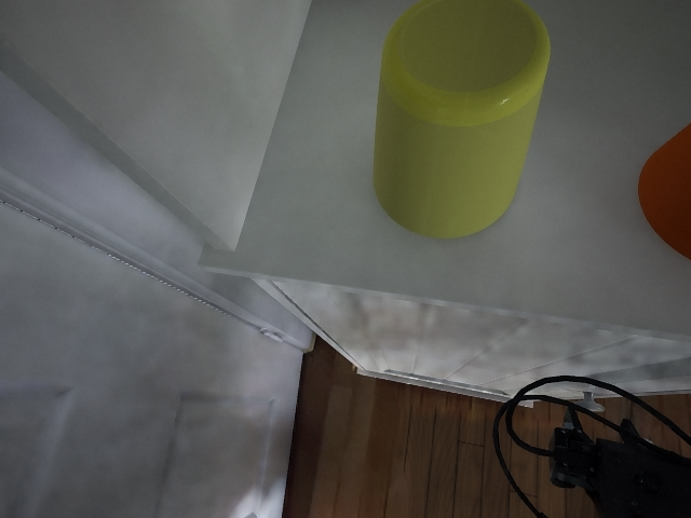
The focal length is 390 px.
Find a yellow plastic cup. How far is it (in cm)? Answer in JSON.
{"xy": [445, 69], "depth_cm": 13.1}
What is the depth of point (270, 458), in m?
0.804
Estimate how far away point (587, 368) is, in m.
0.387
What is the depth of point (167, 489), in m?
0.476
